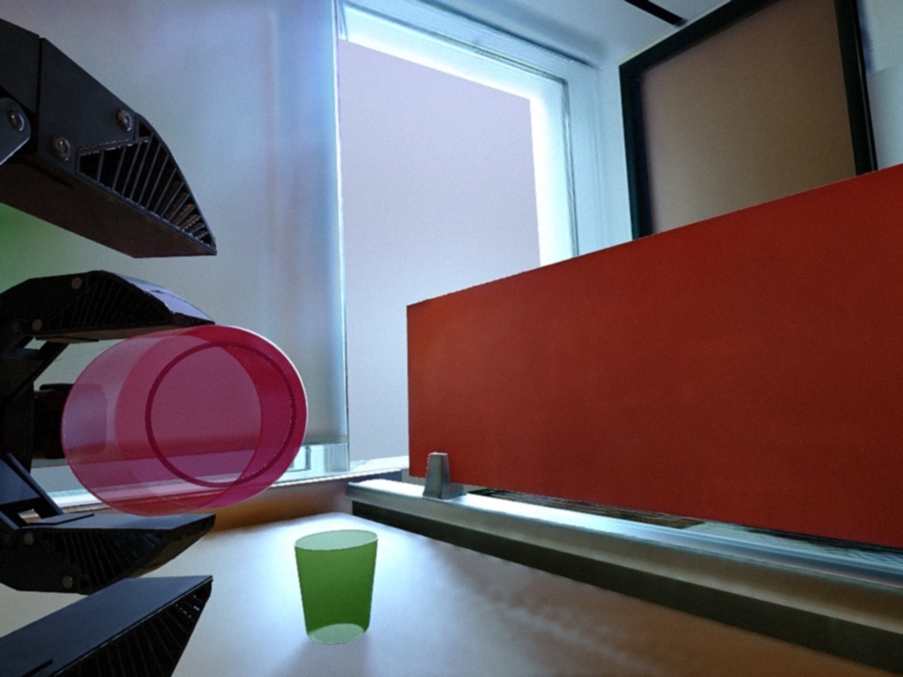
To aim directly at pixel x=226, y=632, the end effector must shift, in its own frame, down.
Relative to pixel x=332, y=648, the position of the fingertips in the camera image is higher.
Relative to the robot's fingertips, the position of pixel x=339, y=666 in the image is lower.
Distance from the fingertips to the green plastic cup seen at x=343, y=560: 0.349 meters.
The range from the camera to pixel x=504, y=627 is 0.526 meters.
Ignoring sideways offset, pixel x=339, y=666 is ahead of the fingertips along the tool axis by 0.295 meters.
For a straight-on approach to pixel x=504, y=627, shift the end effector 0.105 meters right and 0.195 meters down.
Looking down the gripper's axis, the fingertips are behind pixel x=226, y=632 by 0.367 meters.
